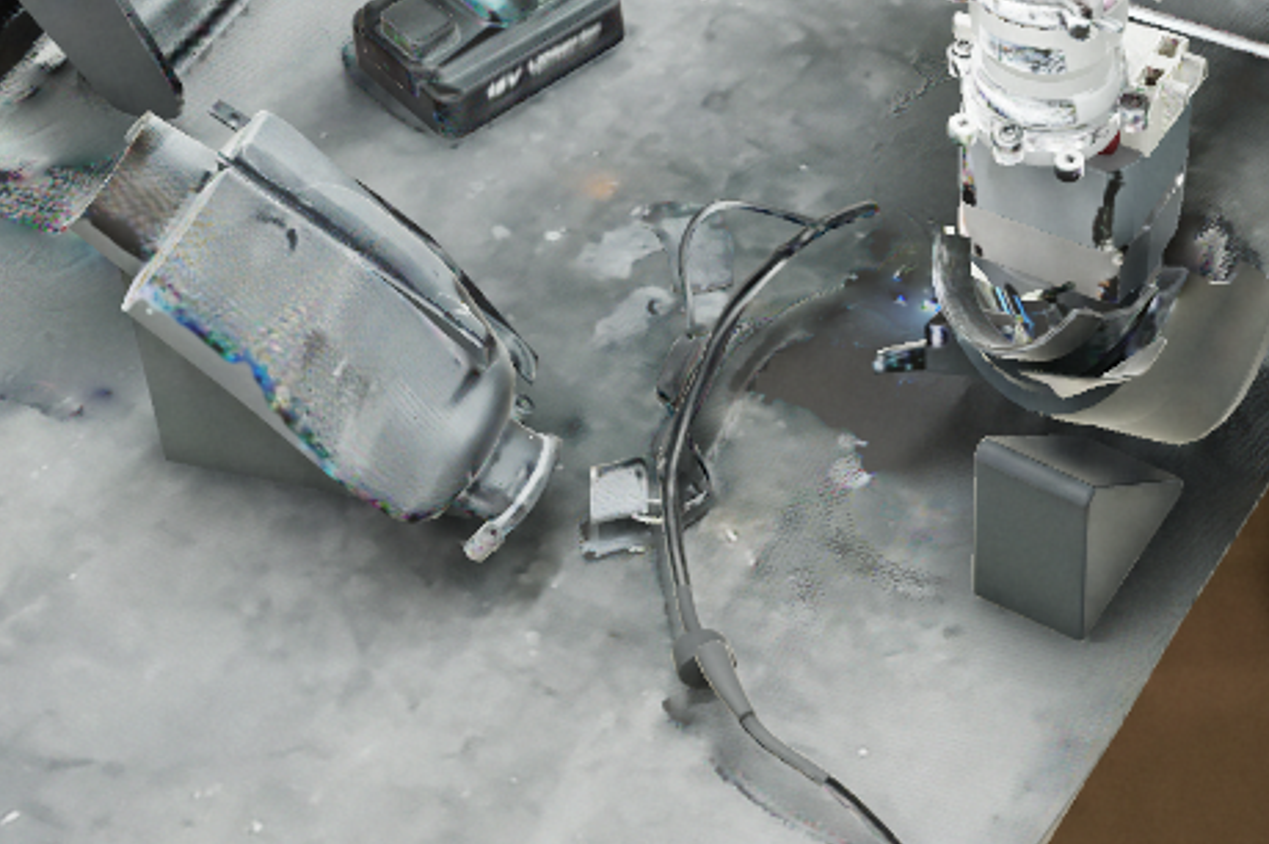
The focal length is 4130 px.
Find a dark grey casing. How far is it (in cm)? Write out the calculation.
Position in the image: (315, 357)
Endpoints: (99, 190), (518, 521)
Apparent size = √((518 − 99)² + (521 − 190)²) = 534 px
Real size ≈ 19.8 cm
Depth = focal length × real size ÷ apparent size = 4130 × 19.8 ÷ 534 = 153.1 cm
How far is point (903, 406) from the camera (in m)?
1.65
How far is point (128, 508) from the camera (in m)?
1.61
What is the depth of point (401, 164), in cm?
175.4
